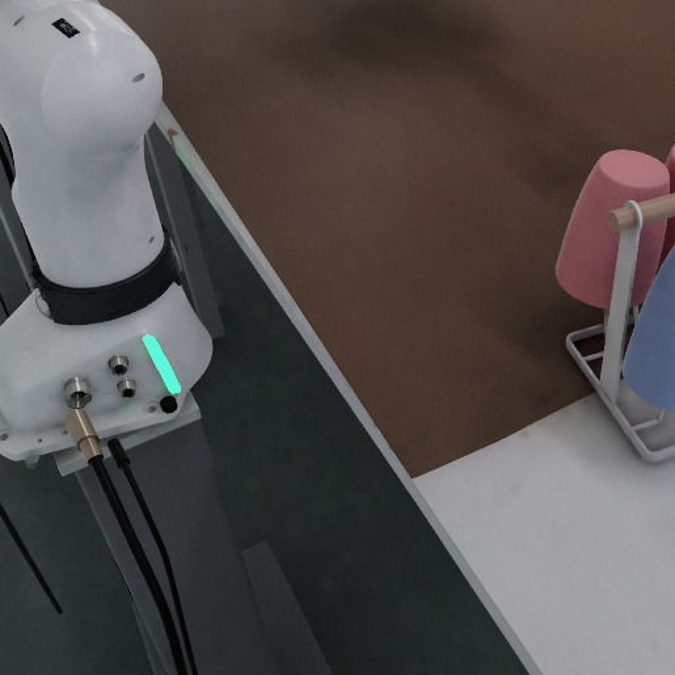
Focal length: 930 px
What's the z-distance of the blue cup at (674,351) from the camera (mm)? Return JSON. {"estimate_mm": 593}
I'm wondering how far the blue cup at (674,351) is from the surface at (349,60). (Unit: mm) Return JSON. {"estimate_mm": 714}
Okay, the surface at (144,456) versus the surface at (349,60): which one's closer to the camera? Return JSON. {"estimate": "surface at (144,456)"}
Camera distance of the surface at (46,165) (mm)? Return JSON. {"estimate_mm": 717}
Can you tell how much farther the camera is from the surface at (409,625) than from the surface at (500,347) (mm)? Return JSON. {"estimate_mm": 658}
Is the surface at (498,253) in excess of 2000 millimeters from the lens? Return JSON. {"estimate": false}
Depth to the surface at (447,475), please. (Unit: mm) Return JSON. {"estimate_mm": 684}
